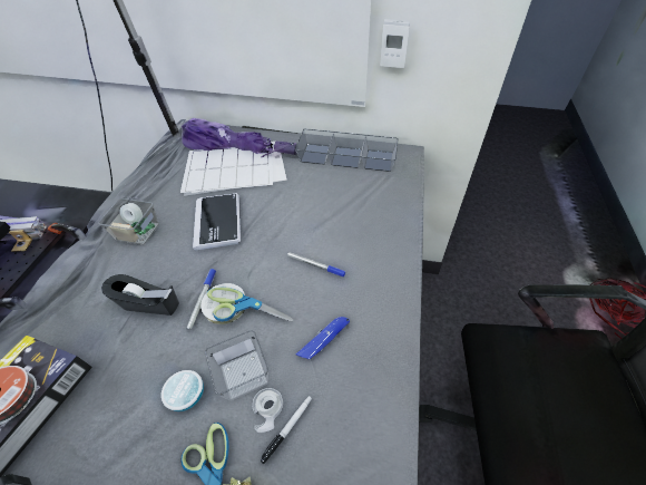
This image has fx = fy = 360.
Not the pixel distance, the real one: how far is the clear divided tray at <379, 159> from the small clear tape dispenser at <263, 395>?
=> About 0.766 metres.
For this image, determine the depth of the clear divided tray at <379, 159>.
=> About 1.137 metres.
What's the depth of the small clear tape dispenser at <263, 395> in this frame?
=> About 0.706 metres.
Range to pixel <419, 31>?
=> About 1.003 metres.
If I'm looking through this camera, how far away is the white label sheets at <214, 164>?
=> About 1.224 metres.
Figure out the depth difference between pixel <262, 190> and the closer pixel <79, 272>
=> About 0.182 metres.
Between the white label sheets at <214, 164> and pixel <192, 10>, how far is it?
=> About 0.435 metres.
